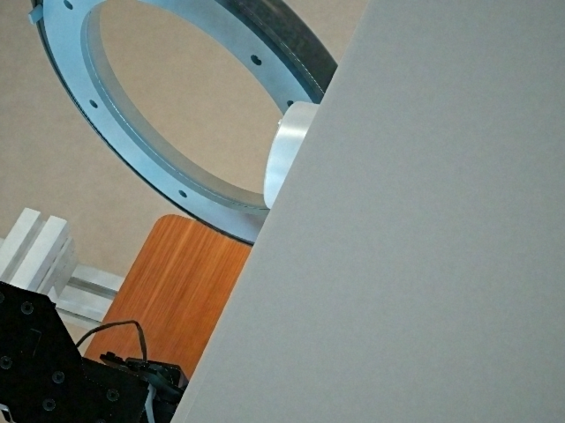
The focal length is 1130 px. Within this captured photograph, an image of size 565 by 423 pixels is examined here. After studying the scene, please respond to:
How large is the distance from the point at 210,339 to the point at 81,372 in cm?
17.9

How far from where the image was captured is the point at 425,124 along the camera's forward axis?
12.95 inches

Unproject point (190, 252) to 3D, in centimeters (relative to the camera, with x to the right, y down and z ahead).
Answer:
(-7.3, 3.2, 88.7)

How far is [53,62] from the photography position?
0.748 meters

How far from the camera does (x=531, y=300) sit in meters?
0.294

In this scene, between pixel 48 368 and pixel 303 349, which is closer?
pixel 303 349

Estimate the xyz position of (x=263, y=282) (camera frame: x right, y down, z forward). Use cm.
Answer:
(-0.5, 1.9, 29.9)

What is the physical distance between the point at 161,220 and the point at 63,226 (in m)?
0.083

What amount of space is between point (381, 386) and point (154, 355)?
571mm

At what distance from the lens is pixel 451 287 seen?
0.297m

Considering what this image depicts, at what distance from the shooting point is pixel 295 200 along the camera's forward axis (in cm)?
31.5

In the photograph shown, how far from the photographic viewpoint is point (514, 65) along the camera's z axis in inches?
13.42

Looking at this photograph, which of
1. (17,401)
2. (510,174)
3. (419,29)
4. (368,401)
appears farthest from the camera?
(17,401)

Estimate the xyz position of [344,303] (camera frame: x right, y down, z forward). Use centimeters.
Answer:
(1.6, 2.4, 29.5)

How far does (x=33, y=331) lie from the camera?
17.93 inches

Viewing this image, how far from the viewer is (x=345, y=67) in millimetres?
343

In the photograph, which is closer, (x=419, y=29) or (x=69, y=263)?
(x=419, y=29)

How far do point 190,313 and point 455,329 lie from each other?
0.579 metres

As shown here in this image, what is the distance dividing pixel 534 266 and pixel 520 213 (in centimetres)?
1.7

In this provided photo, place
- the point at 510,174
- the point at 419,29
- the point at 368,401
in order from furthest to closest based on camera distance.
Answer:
the point at 419,29
the point at 510,174
the point at 368,401

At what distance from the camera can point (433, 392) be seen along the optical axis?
0.279m

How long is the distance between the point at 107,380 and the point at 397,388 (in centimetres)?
21.0

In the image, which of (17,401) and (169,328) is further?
(169,328)
